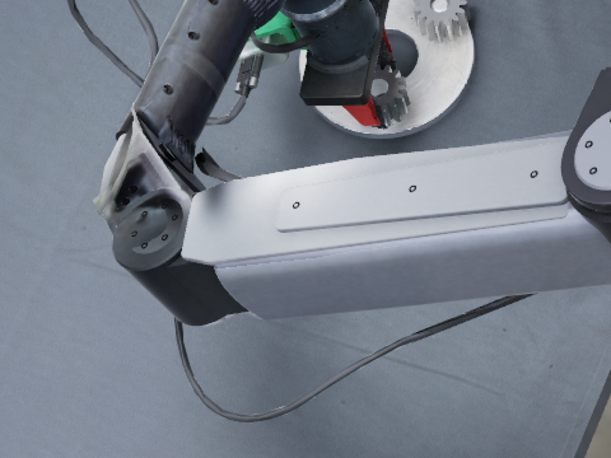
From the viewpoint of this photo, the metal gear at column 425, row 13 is 2.57 meters away.
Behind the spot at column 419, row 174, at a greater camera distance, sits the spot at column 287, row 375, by 0.42 meters.
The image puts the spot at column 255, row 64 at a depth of 2.46 meters.
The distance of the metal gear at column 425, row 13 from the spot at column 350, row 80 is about 0.15 meters.
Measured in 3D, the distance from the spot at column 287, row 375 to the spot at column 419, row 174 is 0.45 meters.
